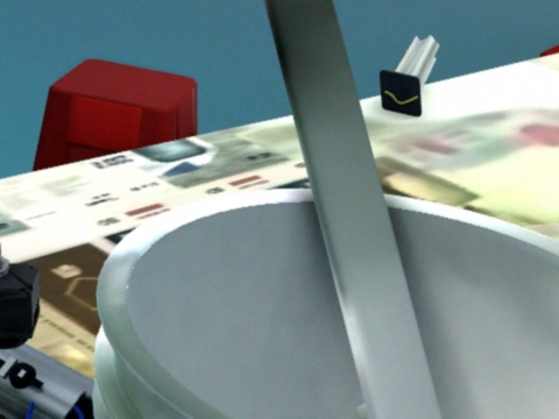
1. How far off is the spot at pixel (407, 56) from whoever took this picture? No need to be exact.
Approximately 1.41 meters
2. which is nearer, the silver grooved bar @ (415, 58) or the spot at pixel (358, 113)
The spot at pixel (358, 113)
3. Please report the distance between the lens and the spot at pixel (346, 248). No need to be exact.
Approximately 0.47 meters
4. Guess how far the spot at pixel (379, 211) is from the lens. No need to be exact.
Approximately 0.48 meters
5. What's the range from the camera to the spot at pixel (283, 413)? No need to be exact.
Approximately 0.53 meters
